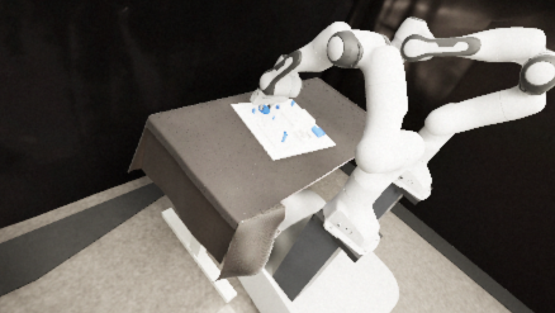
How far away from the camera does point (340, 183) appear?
8.267ft

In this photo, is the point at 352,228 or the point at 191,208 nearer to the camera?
the point at 352,228

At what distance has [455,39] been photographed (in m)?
1.020

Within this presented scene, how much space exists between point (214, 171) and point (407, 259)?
1.725 metres

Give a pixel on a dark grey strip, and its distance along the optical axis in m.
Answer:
(43,254), 1.413 m

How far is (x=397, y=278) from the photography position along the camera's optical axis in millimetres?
1994

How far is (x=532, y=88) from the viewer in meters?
0.916

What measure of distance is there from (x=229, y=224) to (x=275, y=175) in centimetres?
27.6

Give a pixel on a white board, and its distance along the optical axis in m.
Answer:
[269,133], 1.317 m

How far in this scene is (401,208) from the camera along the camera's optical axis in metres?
2.503

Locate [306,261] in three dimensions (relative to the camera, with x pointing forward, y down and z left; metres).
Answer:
(1.181, 0.417, -0.112)

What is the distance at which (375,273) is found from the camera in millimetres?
1595

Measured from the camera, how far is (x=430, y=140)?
123.6 centimetres

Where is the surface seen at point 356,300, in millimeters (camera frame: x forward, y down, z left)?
(1442, 698, -382)

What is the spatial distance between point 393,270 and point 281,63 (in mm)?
1654

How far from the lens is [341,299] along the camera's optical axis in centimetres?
142.1

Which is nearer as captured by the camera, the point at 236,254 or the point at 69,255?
the point at 236,254

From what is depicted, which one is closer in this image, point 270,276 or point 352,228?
point 352,228

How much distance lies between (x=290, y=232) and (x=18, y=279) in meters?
1.262
